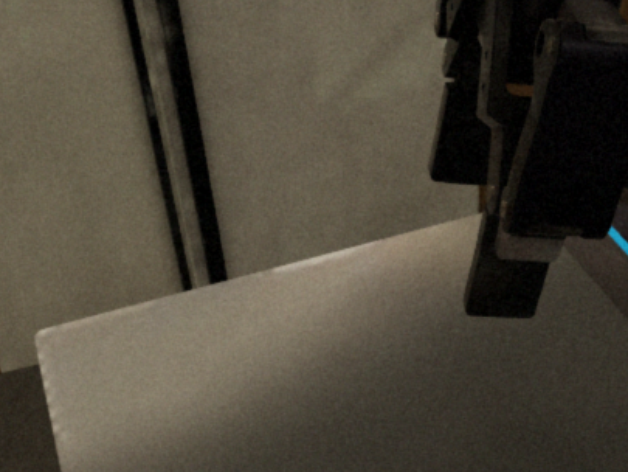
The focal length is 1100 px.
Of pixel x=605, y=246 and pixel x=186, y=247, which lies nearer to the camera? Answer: pixel x=605, y=246
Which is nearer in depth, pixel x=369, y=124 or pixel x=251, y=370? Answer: pixel x=251, y=370
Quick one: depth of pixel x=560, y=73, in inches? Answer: about 9.9 inches
